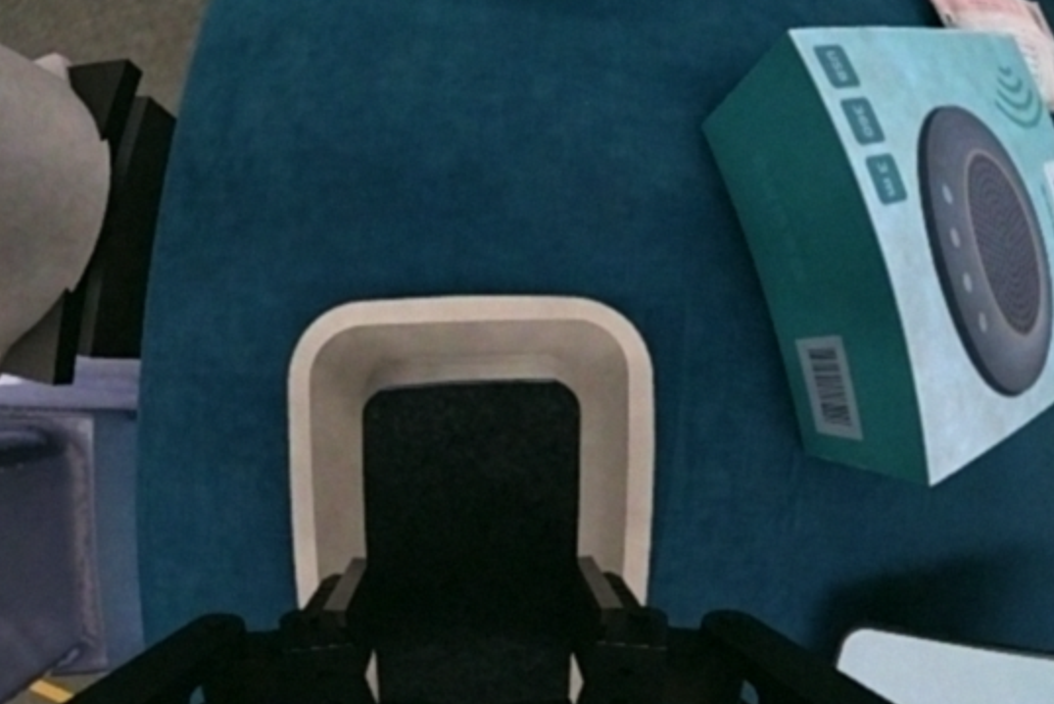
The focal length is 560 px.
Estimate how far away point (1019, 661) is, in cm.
14.0
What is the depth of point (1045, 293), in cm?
13.5
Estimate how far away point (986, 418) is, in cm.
13.9
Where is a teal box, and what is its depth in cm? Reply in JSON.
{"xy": [921, 299], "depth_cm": 13.8}
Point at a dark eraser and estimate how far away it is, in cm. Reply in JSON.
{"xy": [510, 532], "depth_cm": 13.6}
